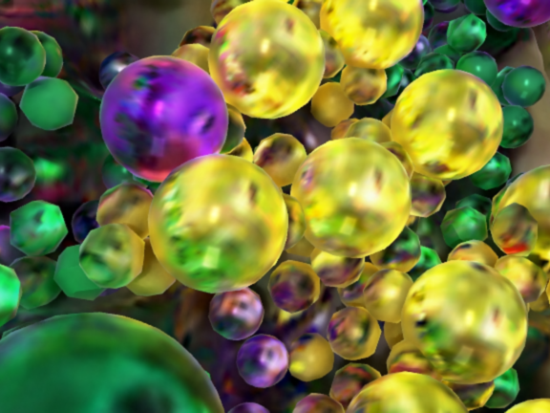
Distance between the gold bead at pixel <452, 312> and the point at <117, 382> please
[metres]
0.081 m

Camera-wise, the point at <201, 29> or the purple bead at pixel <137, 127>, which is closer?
the purple bead at pixel <137, 127>

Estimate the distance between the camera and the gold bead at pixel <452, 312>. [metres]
0.154 m

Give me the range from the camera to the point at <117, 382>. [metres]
0.103 m

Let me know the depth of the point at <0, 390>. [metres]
0.102 m

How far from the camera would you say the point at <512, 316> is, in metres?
0.154 m

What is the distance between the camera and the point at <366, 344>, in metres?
0.171 m

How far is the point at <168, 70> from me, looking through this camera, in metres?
0.154 m

